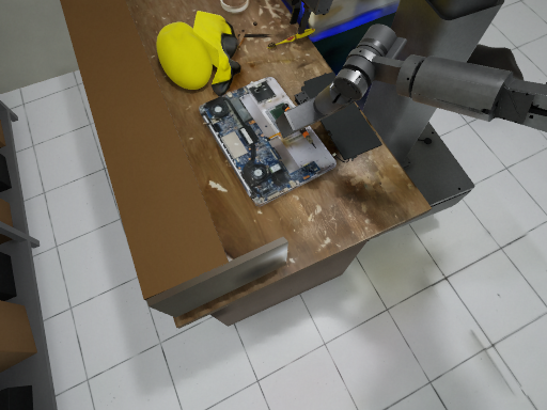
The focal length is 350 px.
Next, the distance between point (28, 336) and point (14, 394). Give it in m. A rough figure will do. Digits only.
0.2
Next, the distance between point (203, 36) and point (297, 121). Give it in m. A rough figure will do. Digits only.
0.5
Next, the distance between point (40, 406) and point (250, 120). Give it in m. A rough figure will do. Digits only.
1.3
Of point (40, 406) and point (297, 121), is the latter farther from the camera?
no
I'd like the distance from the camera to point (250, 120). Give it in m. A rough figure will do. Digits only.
0.9
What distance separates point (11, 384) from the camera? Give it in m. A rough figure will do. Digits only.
1.3
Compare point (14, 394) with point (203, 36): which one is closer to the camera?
point (203, 36)
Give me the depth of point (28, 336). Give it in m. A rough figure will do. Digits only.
1.3
